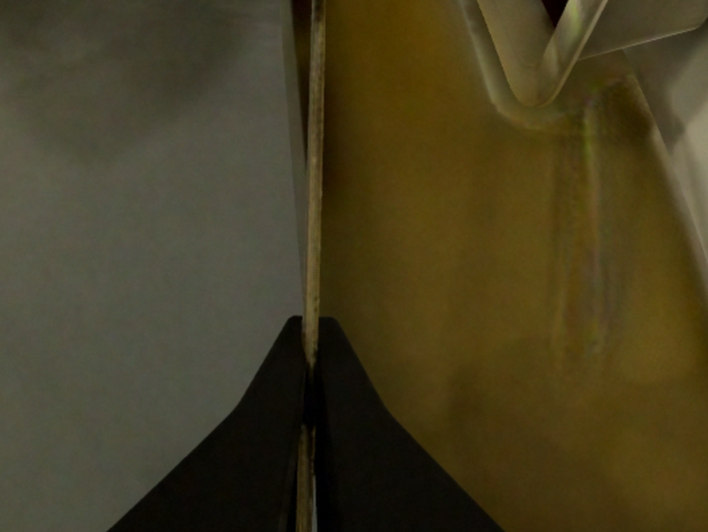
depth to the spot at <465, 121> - 17 cm.
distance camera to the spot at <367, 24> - 18 cm.
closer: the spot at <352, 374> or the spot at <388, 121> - The spot at <352, 374>.
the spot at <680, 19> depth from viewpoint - 14 cm.
